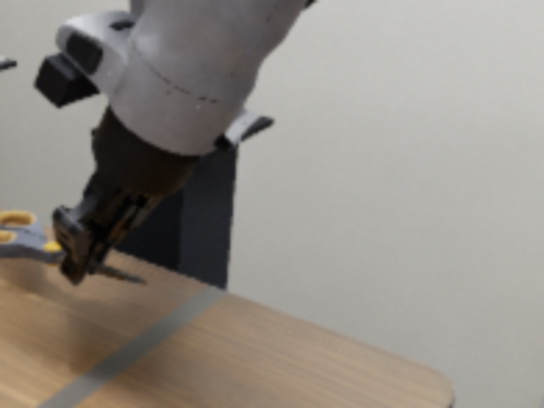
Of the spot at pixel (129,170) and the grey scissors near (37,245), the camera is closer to the spot at pixel (129,170).
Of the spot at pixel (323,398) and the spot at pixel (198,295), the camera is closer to the spot at pixel (323,398).
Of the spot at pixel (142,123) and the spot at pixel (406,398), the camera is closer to the spot at pixel (142,123).
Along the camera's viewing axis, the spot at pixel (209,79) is forty-eight centimetres out.
